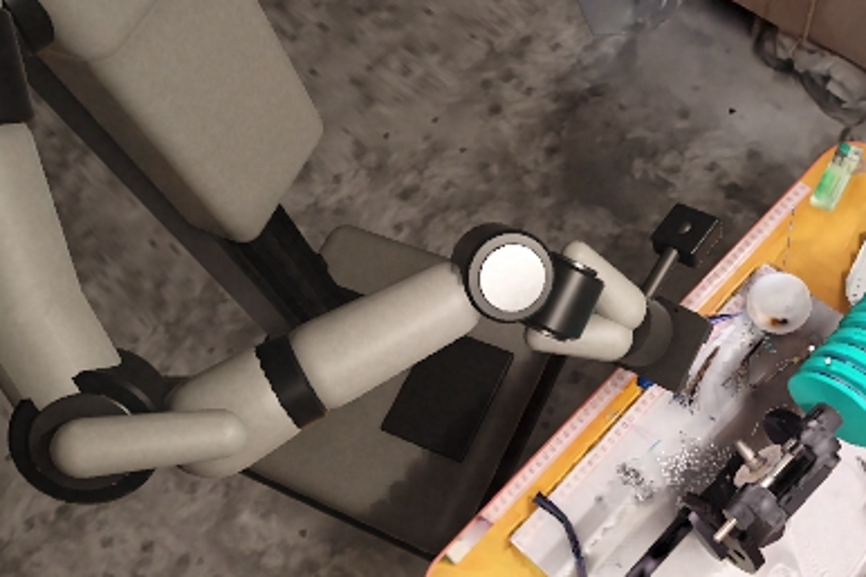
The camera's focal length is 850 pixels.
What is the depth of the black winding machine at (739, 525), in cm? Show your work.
Actual size ~ 6.2 cm
Edge pixels: (699, 494), (765, 545)
Size in pixels = sqrt((765 - 699)**2 + (545 - 494)**2) = 83 px
Depth = focal length * actual size / size in pixels = 850 * 6.2 / 83 = 63.5 cm
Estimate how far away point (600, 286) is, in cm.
62.1
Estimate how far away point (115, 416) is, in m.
0.517
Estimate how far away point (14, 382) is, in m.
0.504
